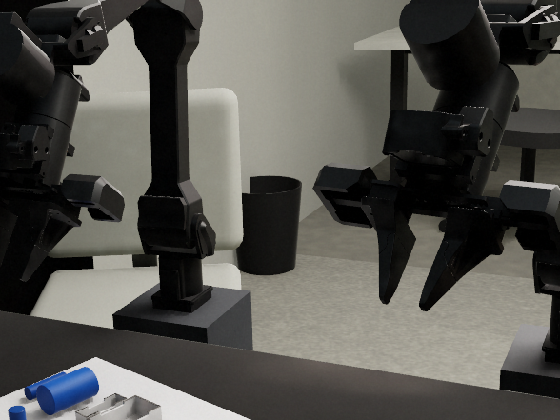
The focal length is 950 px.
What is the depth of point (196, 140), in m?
2.38
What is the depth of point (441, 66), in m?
0.68
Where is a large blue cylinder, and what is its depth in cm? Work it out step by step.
Position in the image: (75, 389)
Edges: (38, 403), (96, 377)
Size in the image = sqrt((96 - 38)^2 + (403 - 377)^2) = 64 px
Real size ≈ 6.6 cm
Depth = focal length * real size / size in the image = 950 * 6.6 / 64 = 98.0 cm
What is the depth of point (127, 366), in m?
1.10
